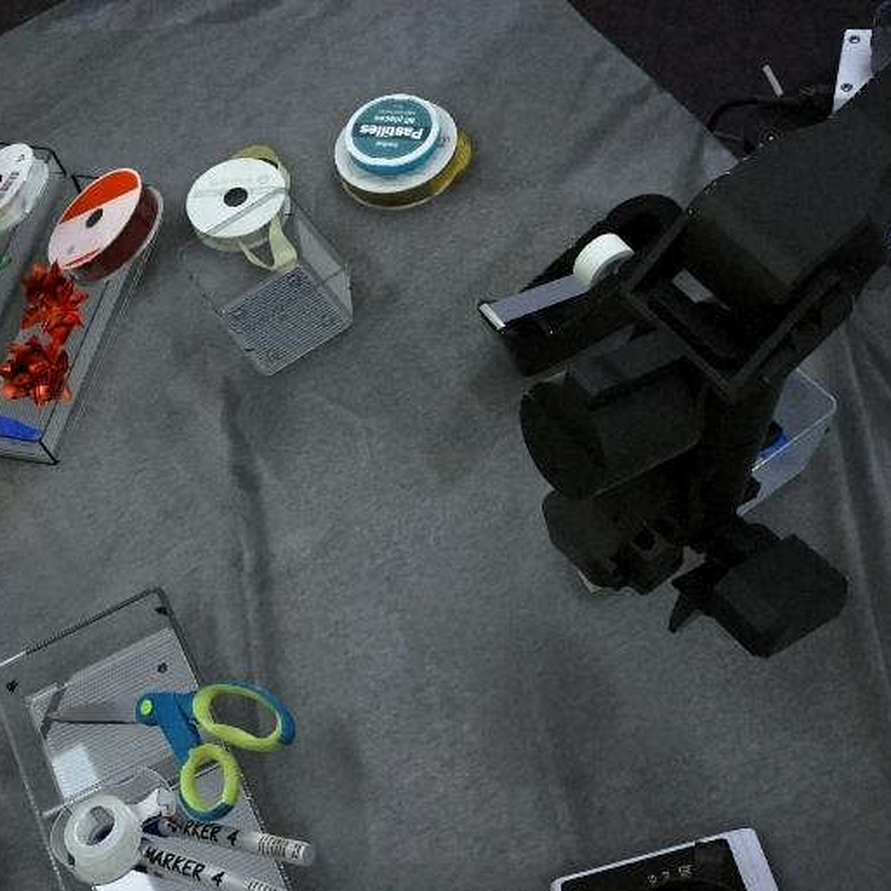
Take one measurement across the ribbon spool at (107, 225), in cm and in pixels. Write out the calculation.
True span ≈ 9.0 cm
Opposite edges: (68, 270), (144, 184)
Apparent span = √((144 − 68)² + (270 − 184)²) = 115 px
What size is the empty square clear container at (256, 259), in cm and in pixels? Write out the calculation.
True span ≈ 11.6 cm
Opposite edges: (235, 213), (318, 345)
Apparent span = √((318 − 235)² + (345 − 213)²) = 156 px
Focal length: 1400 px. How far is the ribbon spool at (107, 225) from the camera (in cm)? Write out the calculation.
Depth = focal length × true span ÷ apparent span = 1400 × 9.0 ÷ 115 = 109.6 cm
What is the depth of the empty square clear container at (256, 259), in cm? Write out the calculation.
Depth = focal length × true span ÷ apparent span = 1400 × 11.6 ÷ 156 = 104.1 cm
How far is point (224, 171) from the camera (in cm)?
115.5
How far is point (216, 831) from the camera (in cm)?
84.3
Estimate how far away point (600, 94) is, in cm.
113.8
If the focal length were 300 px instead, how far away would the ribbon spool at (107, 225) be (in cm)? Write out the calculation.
Depth = focal length × true span ÷ apparent span = 300 × 9.0 ÷ 115 = 23.5 cm
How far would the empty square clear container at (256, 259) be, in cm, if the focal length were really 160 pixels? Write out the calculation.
Depth = focal length × true span ÷ apparent span = 160 × 11.6 ÷ 156 = 11.9 cm
